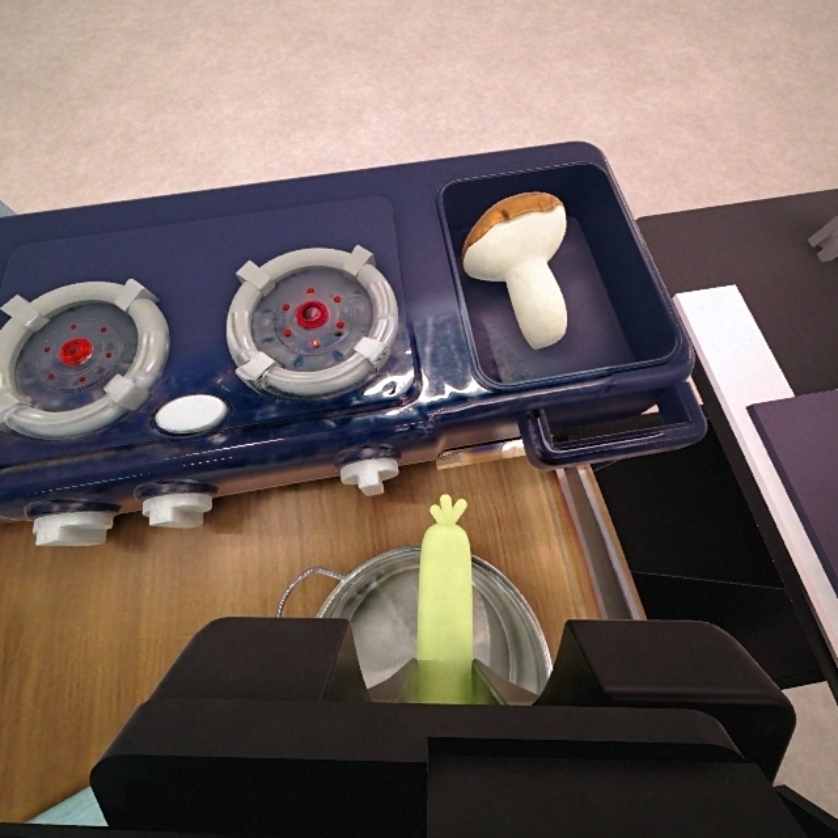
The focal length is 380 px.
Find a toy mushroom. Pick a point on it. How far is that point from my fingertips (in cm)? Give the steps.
Where the fingertips would meet: at (442, 668), depth ~ 14.2 cm
Toy mushroom: at (511, 241), depth ~ 19.1 cm
Forward = object depth - fingertip depth = 19.1 - 14.2 = 4.9 cm
Right of the fingertips ~ 3.8 cm
Down from the fingertips ~ -18.4 cm
Distance = sqrt(forward**2 + right**2 + down**2) = sqrt(4.9**2 + 3.8**2 + (-18.4)**2) = 19.4 cm
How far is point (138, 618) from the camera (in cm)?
18.4
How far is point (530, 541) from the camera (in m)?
0.193
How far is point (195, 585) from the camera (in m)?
0.188
